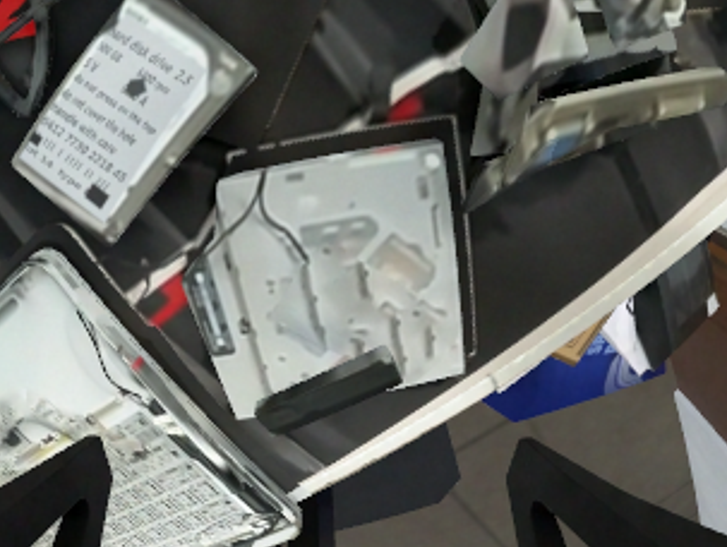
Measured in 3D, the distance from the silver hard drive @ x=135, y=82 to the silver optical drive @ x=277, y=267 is 10.7 cm.
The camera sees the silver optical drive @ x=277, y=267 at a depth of 23.1 cm.
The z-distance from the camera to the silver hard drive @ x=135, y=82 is 19.0 cm.
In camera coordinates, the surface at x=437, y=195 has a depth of 22.6 cm.
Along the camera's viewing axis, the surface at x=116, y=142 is 19.9 cm out.
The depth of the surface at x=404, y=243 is 23.4 cm.
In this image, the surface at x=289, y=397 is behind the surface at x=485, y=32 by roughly 8.4 cm.
